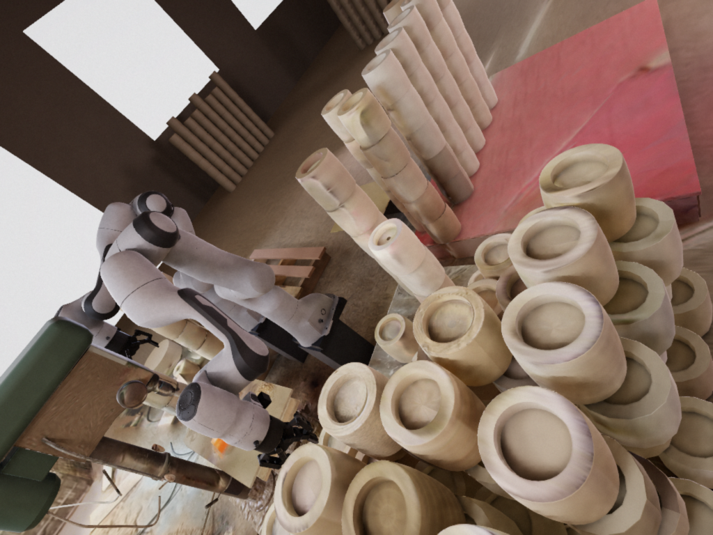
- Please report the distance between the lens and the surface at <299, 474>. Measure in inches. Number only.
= 24.0
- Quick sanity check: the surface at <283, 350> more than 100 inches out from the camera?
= no
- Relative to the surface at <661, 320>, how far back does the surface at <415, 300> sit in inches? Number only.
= 33.5
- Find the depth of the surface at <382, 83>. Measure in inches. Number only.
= 47.7
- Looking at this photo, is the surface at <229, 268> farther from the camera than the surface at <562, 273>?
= yes
